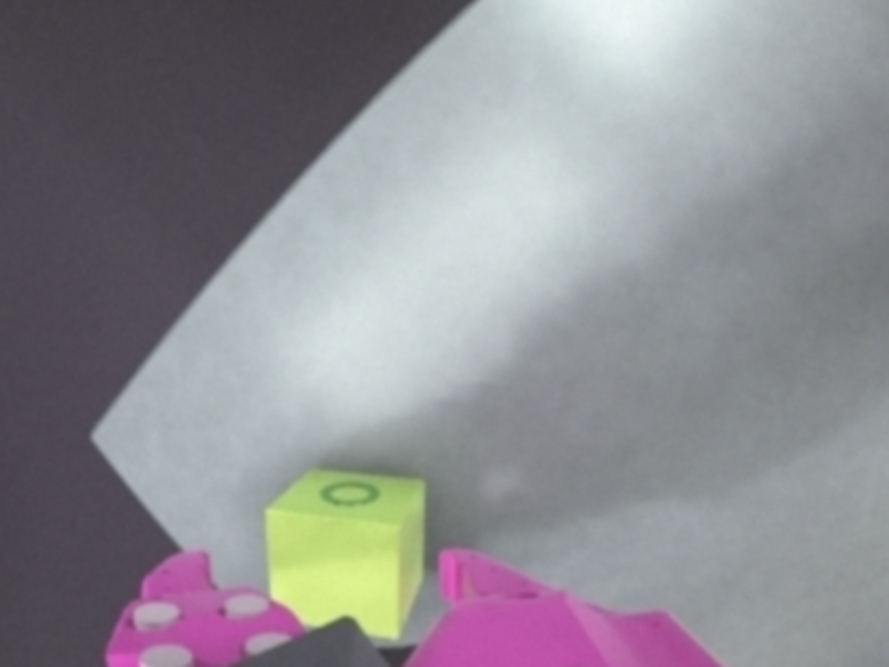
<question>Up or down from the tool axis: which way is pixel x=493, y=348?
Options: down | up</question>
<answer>up</answer>
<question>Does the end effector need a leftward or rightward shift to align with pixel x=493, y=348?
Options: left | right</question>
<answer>right</answer>
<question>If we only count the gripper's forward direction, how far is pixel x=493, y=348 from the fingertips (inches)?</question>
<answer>0.3 inches</answer>
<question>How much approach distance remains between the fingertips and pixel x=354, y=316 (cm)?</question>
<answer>1.3 centimetres</answer>
